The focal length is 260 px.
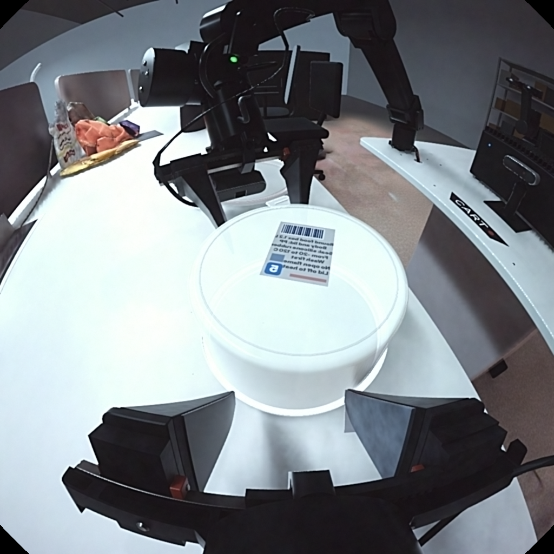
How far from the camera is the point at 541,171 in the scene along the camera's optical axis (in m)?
0.276

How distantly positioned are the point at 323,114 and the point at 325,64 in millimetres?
376

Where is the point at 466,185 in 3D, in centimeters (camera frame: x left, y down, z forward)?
(-41.9, -20.3, 43.4)

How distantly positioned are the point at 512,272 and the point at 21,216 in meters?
1.020

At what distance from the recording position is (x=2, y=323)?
204 millimetres

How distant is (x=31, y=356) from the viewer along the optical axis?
18.0cm

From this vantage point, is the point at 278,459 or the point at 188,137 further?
the point at 188,137

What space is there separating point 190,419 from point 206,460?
0.029 metres

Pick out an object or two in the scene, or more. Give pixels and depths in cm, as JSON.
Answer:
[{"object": "round plastic tub", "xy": [315, 297], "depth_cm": 14.1}, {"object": "red orange cloth", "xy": [93, 133], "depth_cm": 56.8}, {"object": "printed plastic bag", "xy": [71, 153], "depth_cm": 57.7}]

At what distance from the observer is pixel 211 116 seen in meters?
0.202

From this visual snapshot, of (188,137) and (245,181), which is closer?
(245,181)

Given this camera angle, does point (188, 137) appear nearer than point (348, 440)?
No

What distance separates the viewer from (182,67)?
0.161m

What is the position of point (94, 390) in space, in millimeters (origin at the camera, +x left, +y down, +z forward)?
(159, 99, 168)

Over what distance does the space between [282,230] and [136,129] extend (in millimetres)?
855

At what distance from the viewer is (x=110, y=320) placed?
21.9 cm

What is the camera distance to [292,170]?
231 millimetres

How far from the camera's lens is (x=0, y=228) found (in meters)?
0.317
